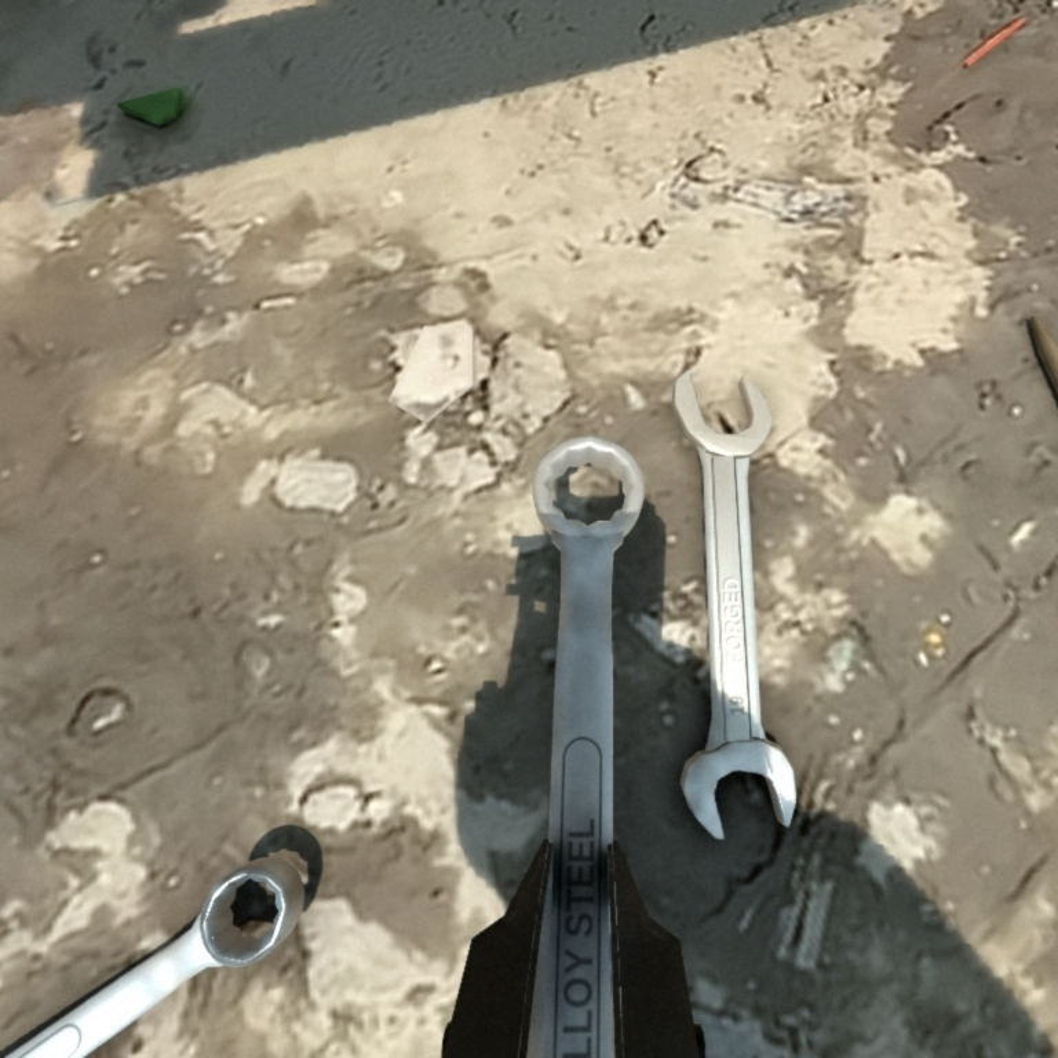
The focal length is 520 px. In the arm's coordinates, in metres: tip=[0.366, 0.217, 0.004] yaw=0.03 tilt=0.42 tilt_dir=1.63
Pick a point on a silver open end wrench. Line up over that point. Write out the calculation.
Silver open end wrench: pixel (728, 520)
Where the gripper would land: (586, 796)
Error right in the image ≈ 0.053 m
Error up in the image ≈ 0.096 m
Image right, in the arm's axes = (cos(yaw), sin(yaw)) = (cos(0.03), sin(0.03)) = (1.000, 0.030)
Image up, in the arm's axes = (-sin(yaw), cos(yaw)) = (-0.030, 1.000)
Move = error right × image right + error up × image up = 0.053 × (1.000, 0.030) + 0.096 × (-0.030, 1.000) = (0.050, 0.098) m
Goal = tip + move = (0.366, 0.217) + (0.050, 0.098) = (0.416, 0.315) m
Distance to move = √(0.050² + 0.098²) = 0.110 m
Already lined up (within 0.02 m)? 0.110 ≥ 0.02, so no
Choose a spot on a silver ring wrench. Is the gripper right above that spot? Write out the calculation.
Silver ring wrench: pixel (142, 988)
Where the gripper would land: (586, 796)
Error right in the image ≈ -0.135 m
Error up in the image ≈ -0.052 m
Image right, in the arm's axes = (cos(yaw), sin(yaw)) = (cos(0.03), sin(0.03)) = (1.000, 0.030)
Image up, in the arm's axes = (-sin(yaw), cos(yaw)) = (-0.030, 1.000)
Move = error right × image right + error up × image up = -0.135 × (1.000, 0.030) + (-0.052) × (-0.030, 1.000) = (-0.133, -0.056) m
Goal = tip + move = (0.366, 0.217) + (-0.133, -0.056) = (0.233, 0.161) m
Distance to move = √((-0.133)² + (-0.056)²) = 0.144 m
Lined up (within 0.02 m)? 0.144 ≥ 0.02, so no
